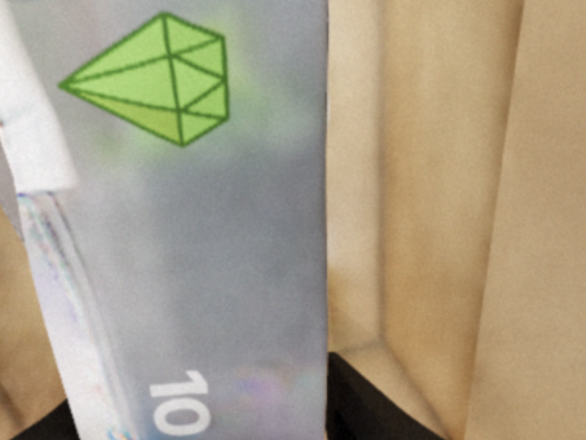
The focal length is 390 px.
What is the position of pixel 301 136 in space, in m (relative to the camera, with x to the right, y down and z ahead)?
(0.000, -0.010, 0.047)

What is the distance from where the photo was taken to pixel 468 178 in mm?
184

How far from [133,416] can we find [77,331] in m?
0.02

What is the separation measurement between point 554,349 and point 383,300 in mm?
161

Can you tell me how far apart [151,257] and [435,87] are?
0.17 metres

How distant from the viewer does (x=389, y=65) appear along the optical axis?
8.81 inches

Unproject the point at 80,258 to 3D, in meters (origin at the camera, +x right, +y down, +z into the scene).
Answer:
(-0.030, 0.005, 0.050)

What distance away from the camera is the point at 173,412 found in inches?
2.57

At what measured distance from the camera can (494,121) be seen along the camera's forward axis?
162 mm

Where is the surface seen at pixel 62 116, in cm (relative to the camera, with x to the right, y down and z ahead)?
(-2.8, -1.2, 4.2)

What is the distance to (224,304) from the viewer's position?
57 millimetres

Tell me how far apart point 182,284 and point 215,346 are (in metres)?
0.01

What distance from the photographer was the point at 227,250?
2.08 inches

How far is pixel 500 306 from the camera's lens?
6.56 inches

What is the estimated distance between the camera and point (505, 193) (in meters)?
0.15

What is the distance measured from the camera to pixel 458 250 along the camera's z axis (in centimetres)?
20.3

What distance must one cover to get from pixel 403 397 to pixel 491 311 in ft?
0.45

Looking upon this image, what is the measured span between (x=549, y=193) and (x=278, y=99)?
0.390 ft
